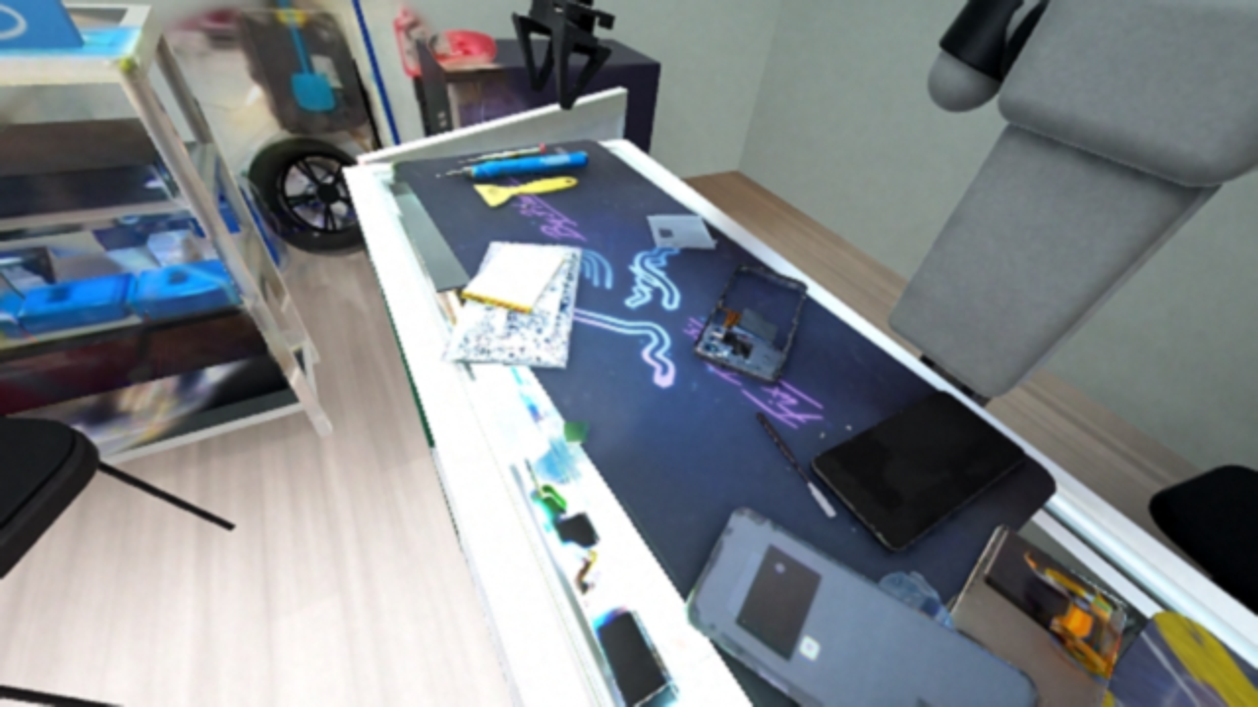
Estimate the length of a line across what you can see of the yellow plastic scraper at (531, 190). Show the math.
Real size ≈ 11.2 cm
Edges: (482, 195), (571, 187)
Size in the image = √((571 − 482)² + (195 − 187)²) = 89 px
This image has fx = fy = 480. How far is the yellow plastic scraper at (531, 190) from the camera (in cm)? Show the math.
Distance from the camera = focal length × real size / size in the image = 480 × 11.2 / 89 = 60.4 cm
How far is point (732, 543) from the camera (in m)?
0.272
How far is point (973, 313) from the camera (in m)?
0.564
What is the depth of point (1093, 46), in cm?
39.7
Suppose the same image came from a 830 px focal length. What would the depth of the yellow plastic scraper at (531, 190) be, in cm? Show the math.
Distance from the camera = focal length × real size / size in the image = 830 × 11.2 / 89 = 104.4 cm
